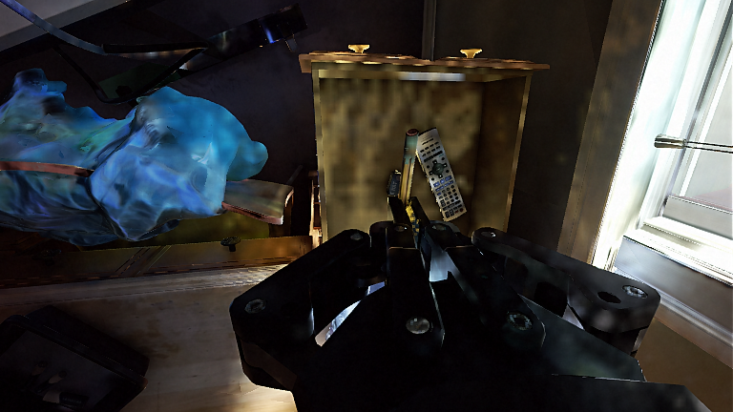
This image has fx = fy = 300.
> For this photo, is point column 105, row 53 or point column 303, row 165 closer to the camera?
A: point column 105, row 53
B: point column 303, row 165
A
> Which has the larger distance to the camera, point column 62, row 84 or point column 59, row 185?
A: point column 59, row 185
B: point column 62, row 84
B
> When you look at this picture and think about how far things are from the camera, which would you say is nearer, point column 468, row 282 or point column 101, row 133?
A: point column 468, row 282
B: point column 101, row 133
A
